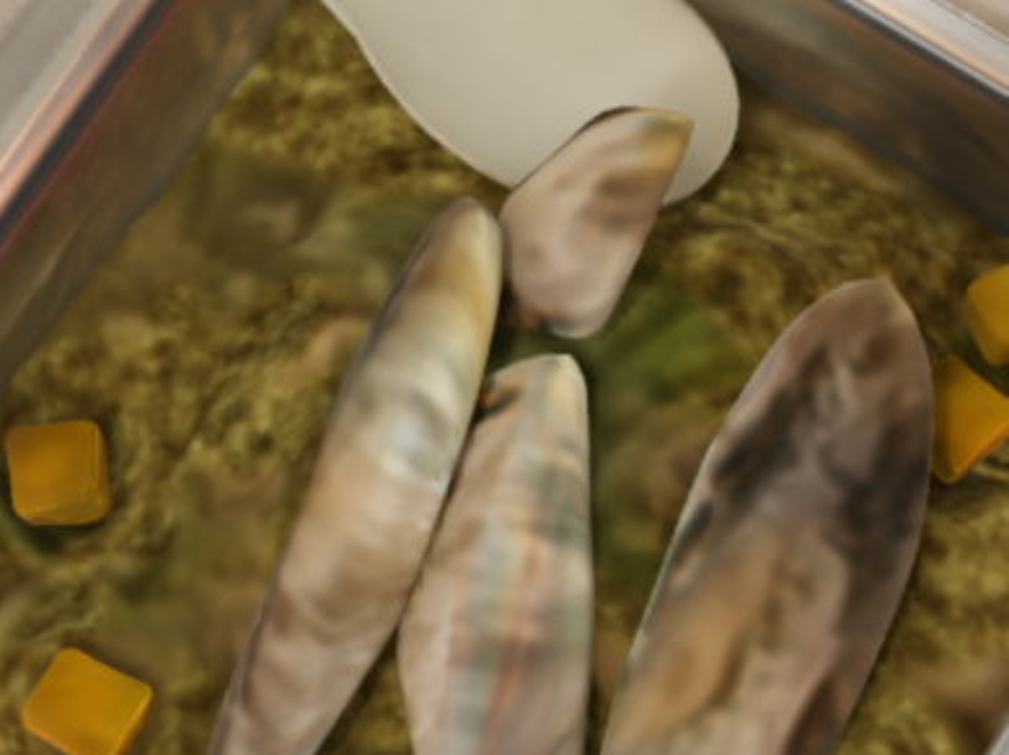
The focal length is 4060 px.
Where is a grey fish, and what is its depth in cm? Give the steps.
Pixel: (780, 627)
Endpoints: (624, 668), (832, 751)
Size in pixels = sqrt((832 - 624)^2 + (751 - 668)^2) = 224 px
Actual size: about 4.4 cm
Distance = focal length * actual size / size in pixels = 4060 * 4.4 / 224 = 79.8 cm
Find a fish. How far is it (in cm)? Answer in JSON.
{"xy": [337, 603], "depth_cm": 80.5}
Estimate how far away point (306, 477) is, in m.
0.833
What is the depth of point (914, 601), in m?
0.815
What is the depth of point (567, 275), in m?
0.801
